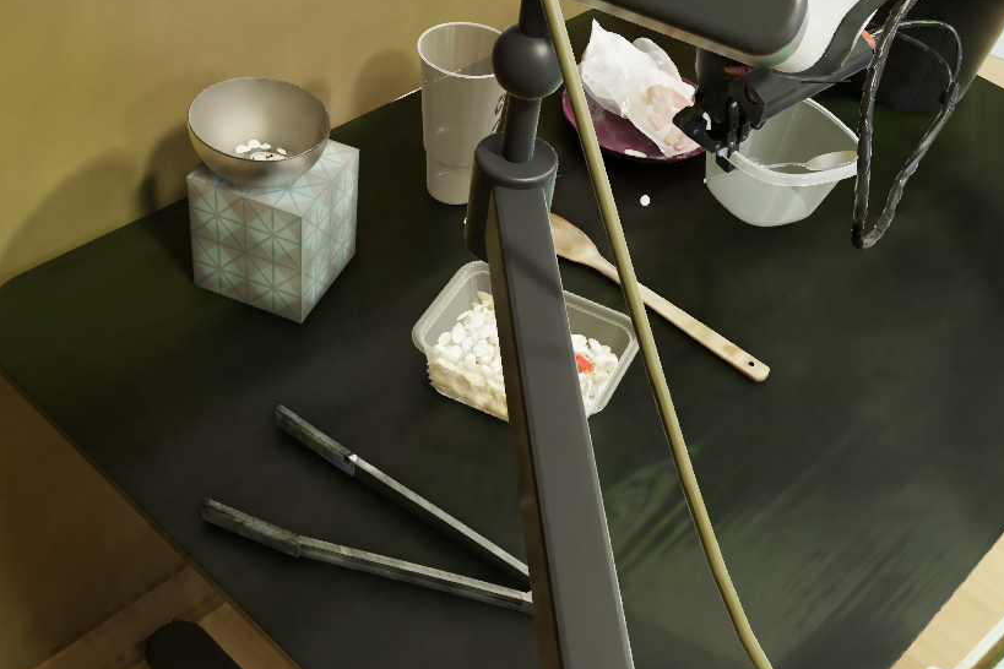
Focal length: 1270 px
Operator: In the real world, how wide is the grey bowl near (x=259, y=115)?
Robot: approximately 0.125 m
Operator: Calculate the distance from the wooden spoon near (x=673, y=316) to the grey bowl near (x=259, y=115).
Robot: approximately 0.436 m
Operator: The grey bowl near (x=259, y=115) — depth?
Robot: approximately 1.163 m
Operator: Give the depth of the clear container near (x=461, y=302) relative to the camera.
Robot: approximately 1.167 m
